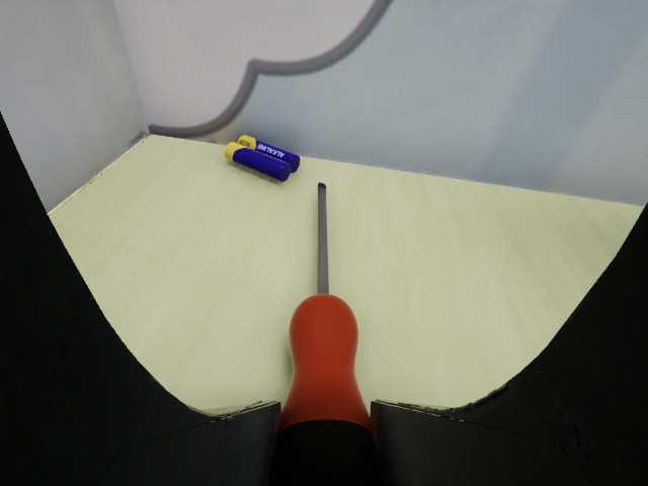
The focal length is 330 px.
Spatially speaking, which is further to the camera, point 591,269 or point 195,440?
point 591,269

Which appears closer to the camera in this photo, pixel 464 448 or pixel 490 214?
pixel 464 448

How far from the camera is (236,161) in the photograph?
0.237m

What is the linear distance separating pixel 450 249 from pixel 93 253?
7.53 inches

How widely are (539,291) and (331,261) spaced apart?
0.112 m

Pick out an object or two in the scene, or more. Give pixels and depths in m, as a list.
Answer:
- red black flathead screwdriver (328, 418): 0.086 m

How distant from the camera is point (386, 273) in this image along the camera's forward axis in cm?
17.4

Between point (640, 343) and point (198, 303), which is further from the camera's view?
point (198, 303)

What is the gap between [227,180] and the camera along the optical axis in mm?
226

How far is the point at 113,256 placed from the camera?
0.536 feet

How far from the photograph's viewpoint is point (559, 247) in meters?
0.209

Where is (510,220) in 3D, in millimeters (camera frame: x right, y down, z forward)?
(128, -16, 227)

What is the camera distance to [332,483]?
75 mm

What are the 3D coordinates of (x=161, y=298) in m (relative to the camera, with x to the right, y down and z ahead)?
(-0.073, 0.025, 0.148)

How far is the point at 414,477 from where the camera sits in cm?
6.2

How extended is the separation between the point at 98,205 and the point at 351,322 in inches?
6.57

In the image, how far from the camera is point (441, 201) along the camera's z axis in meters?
0.235

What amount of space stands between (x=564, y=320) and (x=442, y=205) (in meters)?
0.101
